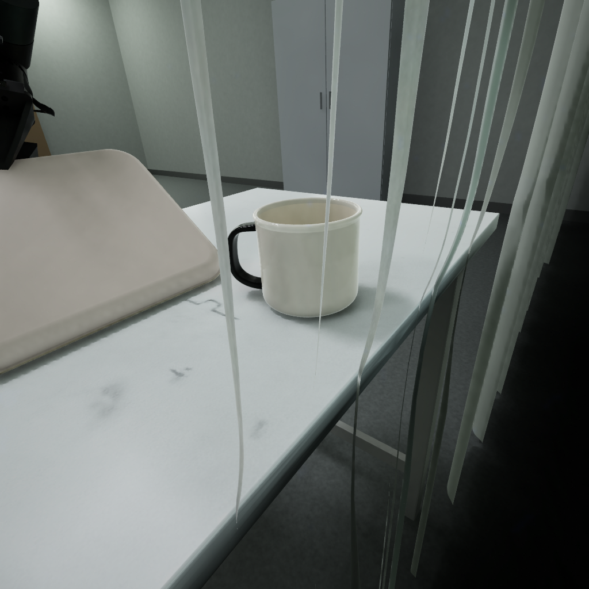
Which is closest to the camera between the surface at <485, 452> and the surface at <221, 429>?
surface at <221, 429>
What's the as-the-crow-flies distance from the surface at <520, 548> to the surface at <221, 429>, in centimeters? Digits only.
96.9
ok so the surface at <549, 444> and the surface at <207, 417>, which one is further away from the camera in this shot
surface at <549, 444>
Need depth of the surface at <291, 277> from the camera. In centimeters, please. Digits only.
28.8
Distance from camera to the surface at <520, 548> minus distance to the surface at <230, 446>: what is it, in centimeters? Digits only.
61.8
